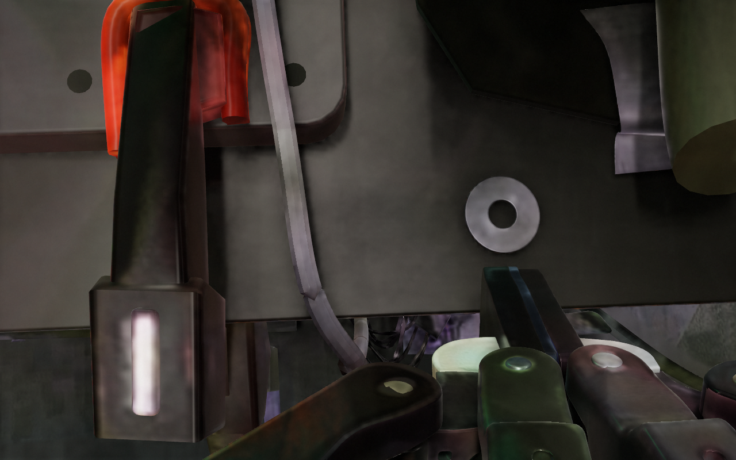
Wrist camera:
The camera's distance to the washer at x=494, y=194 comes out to 0.208 metres.
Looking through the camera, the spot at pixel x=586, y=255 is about 0.208 metres away.
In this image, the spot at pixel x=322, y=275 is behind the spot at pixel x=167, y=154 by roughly 0.033 metres.
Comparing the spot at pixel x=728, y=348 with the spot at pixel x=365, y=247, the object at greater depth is the spot at pixel x=728, y=348.
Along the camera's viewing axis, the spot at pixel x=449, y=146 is 0.212 metres out.
